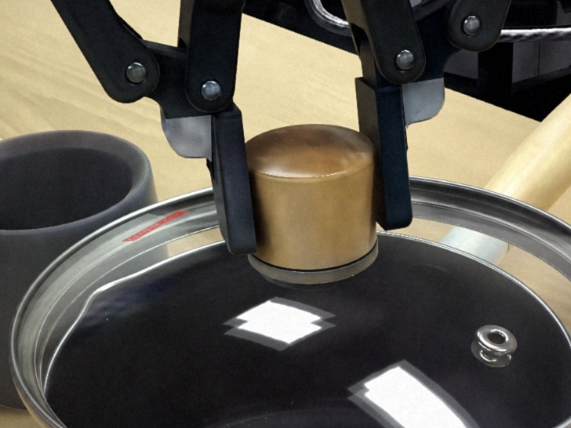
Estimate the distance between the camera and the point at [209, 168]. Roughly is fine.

13 inches

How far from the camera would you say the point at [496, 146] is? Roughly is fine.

27 inches

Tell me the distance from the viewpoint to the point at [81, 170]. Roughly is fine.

21 inches

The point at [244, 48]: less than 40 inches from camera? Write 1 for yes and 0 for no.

1

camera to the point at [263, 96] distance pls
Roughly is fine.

30 inches

